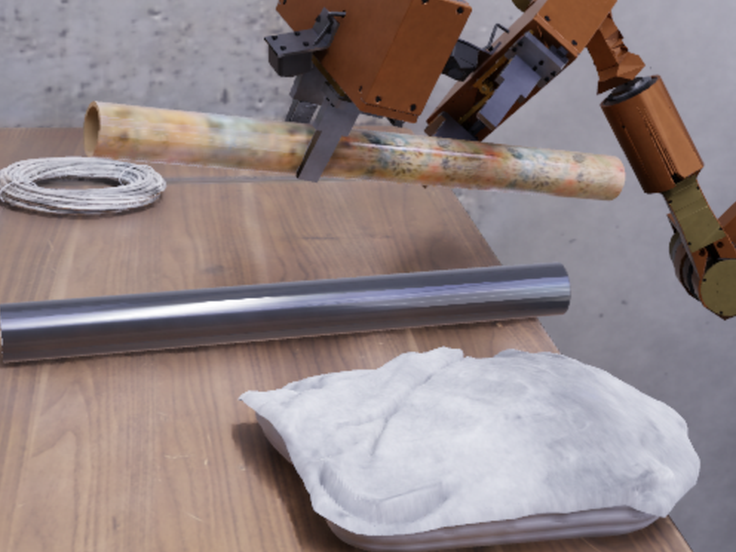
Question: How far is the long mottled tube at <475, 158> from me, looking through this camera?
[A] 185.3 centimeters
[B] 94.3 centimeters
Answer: B

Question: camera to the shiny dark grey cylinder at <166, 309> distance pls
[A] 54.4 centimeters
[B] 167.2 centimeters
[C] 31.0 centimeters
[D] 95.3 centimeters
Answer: D

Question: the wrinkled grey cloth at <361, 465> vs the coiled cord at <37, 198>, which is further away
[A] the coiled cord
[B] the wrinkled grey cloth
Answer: A

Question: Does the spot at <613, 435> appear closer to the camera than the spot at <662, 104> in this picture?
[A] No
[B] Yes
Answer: B

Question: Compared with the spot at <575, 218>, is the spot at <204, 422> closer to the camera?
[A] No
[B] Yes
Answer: B

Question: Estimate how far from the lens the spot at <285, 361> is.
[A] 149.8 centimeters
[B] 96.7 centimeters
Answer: B

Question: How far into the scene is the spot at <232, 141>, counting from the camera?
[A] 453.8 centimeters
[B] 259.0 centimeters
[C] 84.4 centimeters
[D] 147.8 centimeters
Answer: C

